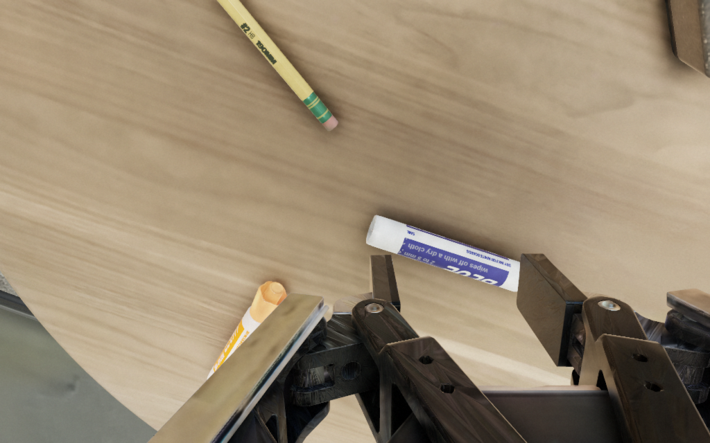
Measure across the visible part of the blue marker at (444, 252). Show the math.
True span ≈ 1.7 cm
Edges: (440, 267), (449, 238)
Span in pixels = √((449 - 440)² + (267 - 238)²) = 30 px
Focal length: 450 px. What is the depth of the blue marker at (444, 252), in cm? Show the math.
Depth = focal length × true span / span in pixels = 450 × 1.7 / 30 = 25.5 cm
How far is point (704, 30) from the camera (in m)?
0.162
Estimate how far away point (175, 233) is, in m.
0.280
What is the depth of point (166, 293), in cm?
31.3
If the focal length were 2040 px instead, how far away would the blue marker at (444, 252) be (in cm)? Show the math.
Depth = focal length × true span / span in pixels = 2040 × 1.7 / 30 = 115.6 cm
